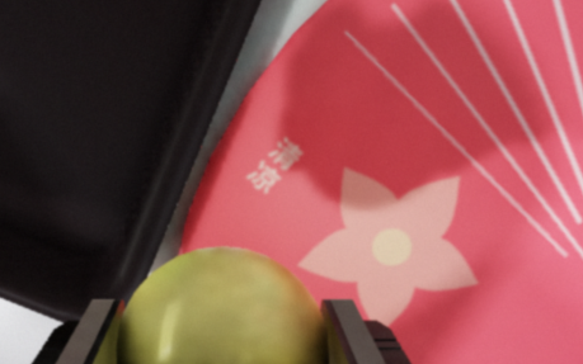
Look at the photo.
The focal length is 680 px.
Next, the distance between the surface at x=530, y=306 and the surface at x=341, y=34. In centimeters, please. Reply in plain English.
A straight line from the surface at x=530, y=306 to the surface at x=341, y=34 would be 12.4 centimeters long.
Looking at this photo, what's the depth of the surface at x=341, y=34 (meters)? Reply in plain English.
The z-distance from the camera to the surface at x=341, y=34 is 0.243 meters.
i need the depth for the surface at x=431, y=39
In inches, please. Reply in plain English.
Seen from the camera, the surface at x=431, y=39 lies at a depth of 9.6 inches.
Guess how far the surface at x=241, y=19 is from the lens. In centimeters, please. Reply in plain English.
The surface at x=241, y=19 has a depth from the camera of 21.0 centimeters.
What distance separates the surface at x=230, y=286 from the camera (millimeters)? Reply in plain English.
The surface at x=230, y=286 is at a depth of 136 millimeters.
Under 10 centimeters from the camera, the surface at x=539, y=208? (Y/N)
N
